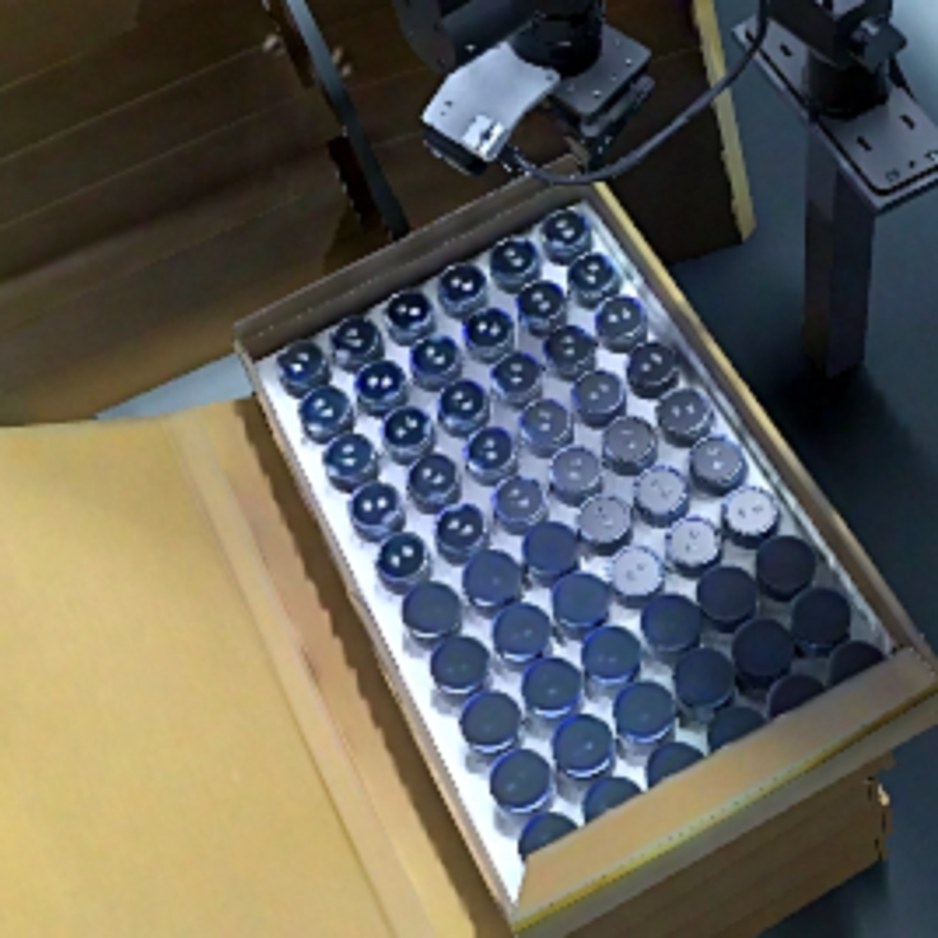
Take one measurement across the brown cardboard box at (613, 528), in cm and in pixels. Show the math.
Physical span ~ 30.9 cm
Opposite edges: (374, 653), (783, 441)
Apparent span = sqrt((783 - 374)**2 + (653 - 441)**2) = 461 px
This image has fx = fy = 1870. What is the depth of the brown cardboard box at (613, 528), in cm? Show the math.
Depth = focal length * physical span / apparent span = 1870 * 30.9 / 461 = 125.3 cm
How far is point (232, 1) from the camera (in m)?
1.631
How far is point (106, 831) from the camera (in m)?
1.110
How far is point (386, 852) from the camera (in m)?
1.185
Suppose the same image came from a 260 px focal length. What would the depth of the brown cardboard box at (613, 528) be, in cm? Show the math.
Depth = focal length * physical span / apparent span = 260 * 30.9 / 461 = 17.4 cm
